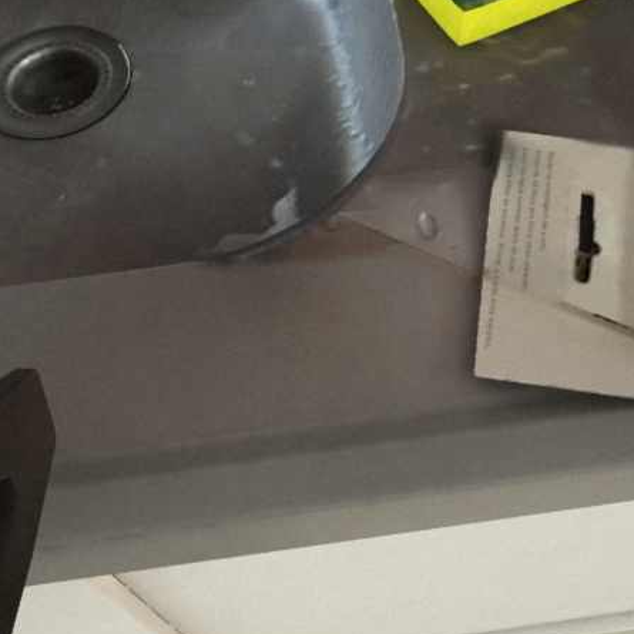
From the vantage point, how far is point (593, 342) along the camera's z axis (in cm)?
27.5

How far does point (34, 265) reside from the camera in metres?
0.428

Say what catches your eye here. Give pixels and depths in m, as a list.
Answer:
- sink drain strainer (20, 94): 0.506 m

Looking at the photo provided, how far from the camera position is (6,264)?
429mm

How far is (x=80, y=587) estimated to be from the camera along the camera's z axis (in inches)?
18.70

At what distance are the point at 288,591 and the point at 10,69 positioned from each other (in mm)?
428

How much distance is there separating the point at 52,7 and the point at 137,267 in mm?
220

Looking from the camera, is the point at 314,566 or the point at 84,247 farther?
the point at 314,566

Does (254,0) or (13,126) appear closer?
(13,126)

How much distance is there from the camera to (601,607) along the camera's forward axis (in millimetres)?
937

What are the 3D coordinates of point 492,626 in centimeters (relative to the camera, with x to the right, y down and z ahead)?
(19.8, 34.8, 94.9)

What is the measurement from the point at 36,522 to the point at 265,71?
1.361 feet

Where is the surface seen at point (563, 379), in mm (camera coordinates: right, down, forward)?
(80, 20, 268)

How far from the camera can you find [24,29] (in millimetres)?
520

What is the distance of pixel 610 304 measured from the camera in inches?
11.13

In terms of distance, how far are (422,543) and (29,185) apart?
0.344 m

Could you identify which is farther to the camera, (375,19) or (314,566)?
(314,566)

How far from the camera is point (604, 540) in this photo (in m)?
0.635
